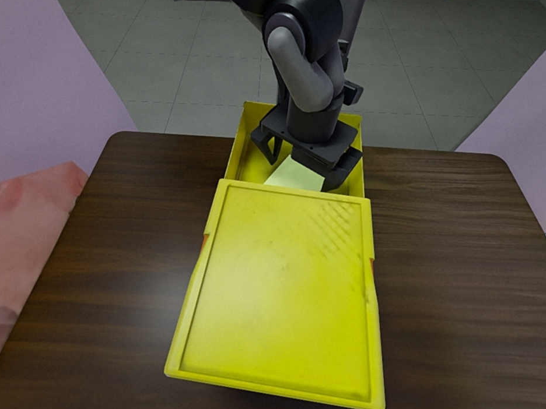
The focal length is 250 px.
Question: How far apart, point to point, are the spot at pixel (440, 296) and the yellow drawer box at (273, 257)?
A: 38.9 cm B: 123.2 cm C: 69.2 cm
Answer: A

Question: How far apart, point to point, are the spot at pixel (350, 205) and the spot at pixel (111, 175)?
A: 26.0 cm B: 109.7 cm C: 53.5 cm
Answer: C

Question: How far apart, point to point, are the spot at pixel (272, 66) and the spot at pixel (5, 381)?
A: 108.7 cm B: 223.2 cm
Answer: B

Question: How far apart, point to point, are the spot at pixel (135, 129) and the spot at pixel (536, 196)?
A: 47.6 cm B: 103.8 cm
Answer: B

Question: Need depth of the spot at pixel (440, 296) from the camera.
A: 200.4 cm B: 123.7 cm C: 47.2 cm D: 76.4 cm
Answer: C

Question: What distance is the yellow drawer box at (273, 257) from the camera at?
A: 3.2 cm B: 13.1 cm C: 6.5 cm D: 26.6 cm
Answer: D

